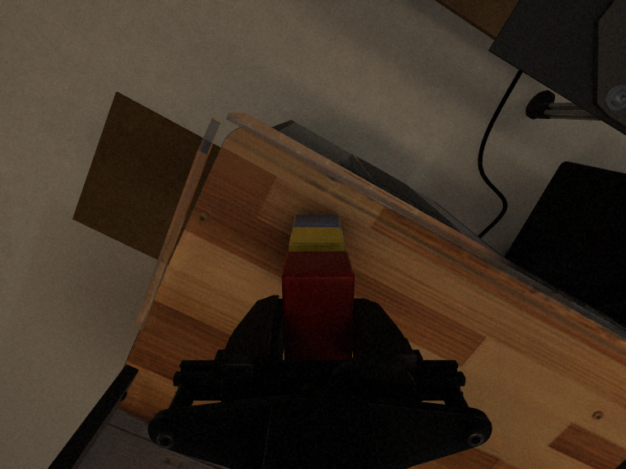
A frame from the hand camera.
Identify the one closer to the camera: the red wooden arch block @ [313, 291] or pixel [240, 446].
Answer:
Pixel [240, 446].
Using depth, how far is pixel [336, 231] from the red wooden arch block @ [313, 291] (cm)?
Answer:
5.6 centimetres.
Pixel [199, 284] and pixel [567, 52]: distance (cm)?
Answer:
23.9 centimetres.
Compared with pixel [209, 371], is pixel [199, 284] closer to the camera? Return a boolean.
Answer:
False
Depth of pixel [567, 52] from the viewer (cm)?
Answer:
15.1 centimetres.
distance camera pixel [217, 216]
(Unit: cm)
Answer:
23.6 centimetres.
Which lies at a shorter distance from the camera: pixel [155, 233] or pixel [336, 231]?
Answer:
Pixel [336, 231].
